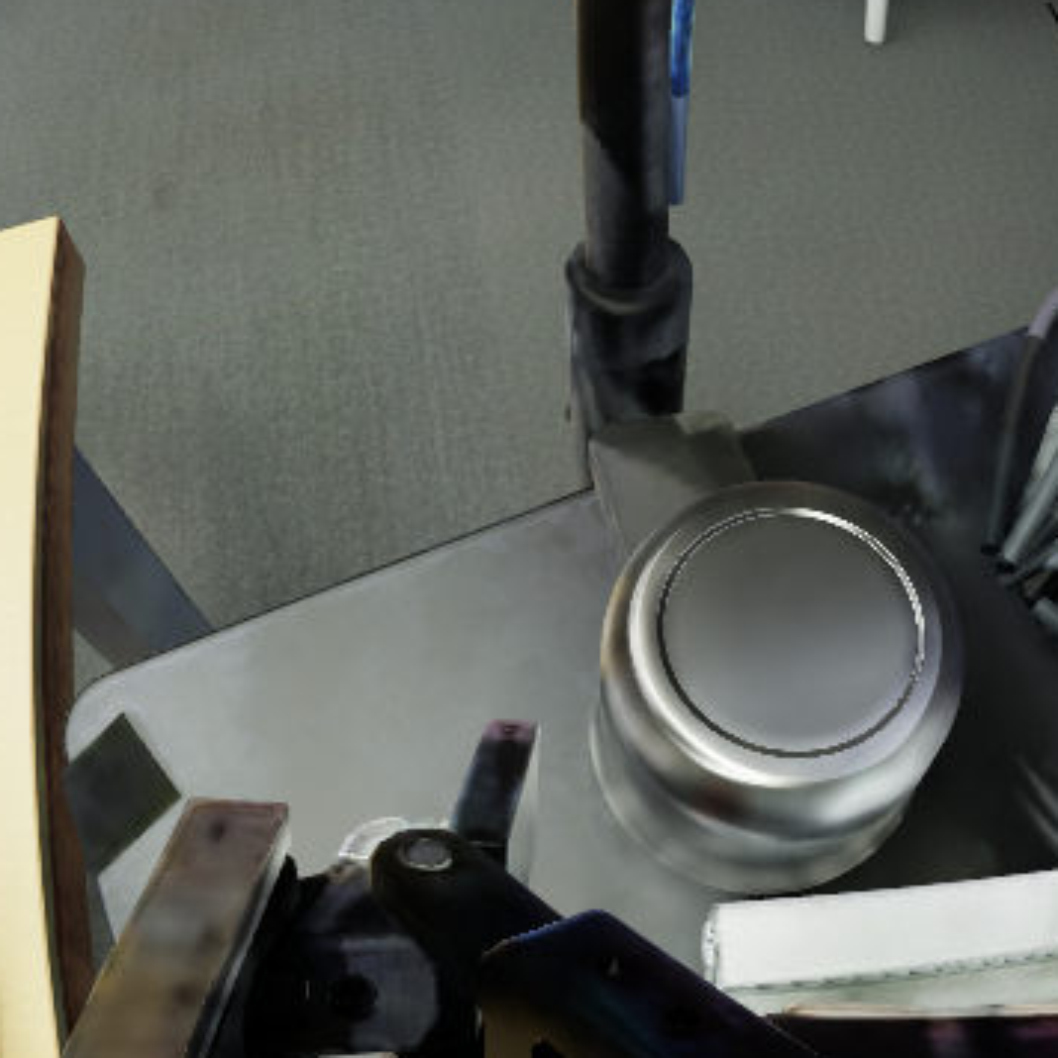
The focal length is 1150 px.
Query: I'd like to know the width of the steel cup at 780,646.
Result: 64 mm.
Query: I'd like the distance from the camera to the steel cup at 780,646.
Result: 200 mm.
